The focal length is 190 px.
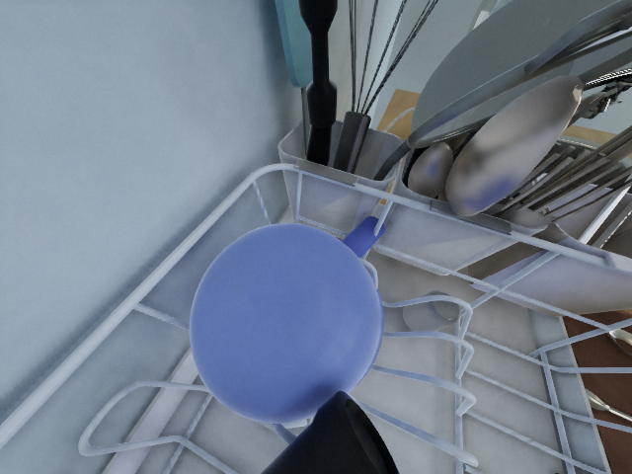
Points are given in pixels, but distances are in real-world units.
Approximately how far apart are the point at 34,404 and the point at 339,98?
0.41m

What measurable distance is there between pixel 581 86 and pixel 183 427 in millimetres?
286

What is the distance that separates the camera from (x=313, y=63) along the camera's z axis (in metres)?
0.10

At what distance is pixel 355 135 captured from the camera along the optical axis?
0.17 m

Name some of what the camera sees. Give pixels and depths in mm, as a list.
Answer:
- black utensil handle (327, 89): 104 mm
- blue round utensil (318, 333): 76 mm
- white wire dish rack (32, 404): 66 mm
- wire whisk (346, 146): 174 mm

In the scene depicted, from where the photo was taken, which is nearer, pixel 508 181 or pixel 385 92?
pixel 508 181

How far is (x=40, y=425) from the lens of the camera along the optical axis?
0.266ft

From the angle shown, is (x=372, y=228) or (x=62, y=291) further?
(x=372, y=228)

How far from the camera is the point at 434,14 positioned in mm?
657

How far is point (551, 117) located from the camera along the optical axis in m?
0.07

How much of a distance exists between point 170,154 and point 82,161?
1.27 inches

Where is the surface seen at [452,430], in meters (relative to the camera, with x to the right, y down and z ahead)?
(0.108, 0.153, 0.151)

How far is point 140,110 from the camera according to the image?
7.7 cm

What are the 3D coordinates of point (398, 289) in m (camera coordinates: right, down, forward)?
(0.092, 0.059, 0.214)

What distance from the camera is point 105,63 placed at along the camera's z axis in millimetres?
64

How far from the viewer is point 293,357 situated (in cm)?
7.4

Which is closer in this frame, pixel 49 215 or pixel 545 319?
pixel 49 215

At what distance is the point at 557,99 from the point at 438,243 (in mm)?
109
